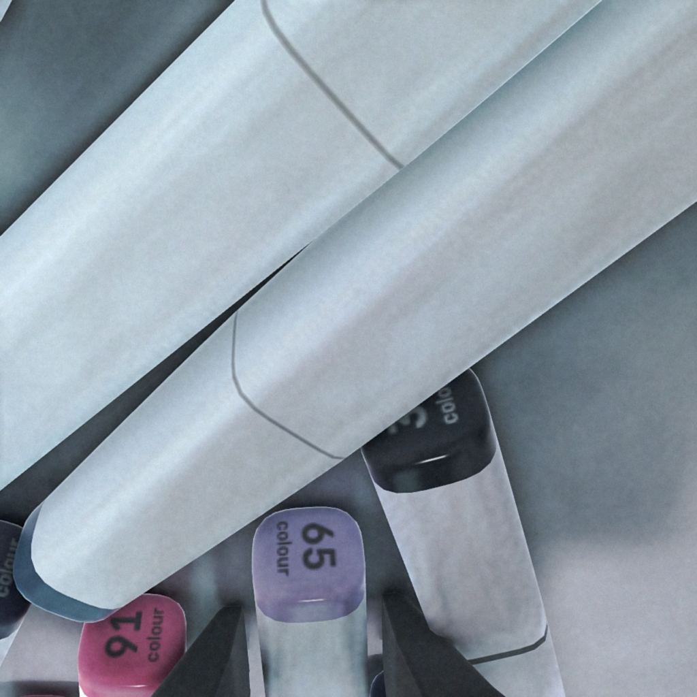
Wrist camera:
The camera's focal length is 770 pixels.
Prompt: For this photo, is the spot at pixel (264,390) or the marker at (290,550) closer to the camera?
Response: spot at pixel (264,390)

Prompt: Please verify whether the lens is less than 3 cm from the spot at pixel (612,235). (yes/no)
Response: No.

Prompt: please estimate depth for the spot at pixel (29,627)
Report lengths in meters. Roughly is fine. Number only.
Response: 0.11

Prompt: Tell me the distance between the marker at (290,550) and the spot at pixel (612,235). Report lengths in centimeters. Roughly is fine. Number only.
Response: 5

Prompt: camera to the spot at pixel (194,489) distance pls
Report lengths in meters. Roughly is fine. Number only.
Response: 0.07

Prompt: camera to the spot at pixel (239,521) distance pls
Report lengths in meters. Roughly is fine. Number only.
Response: 0.07

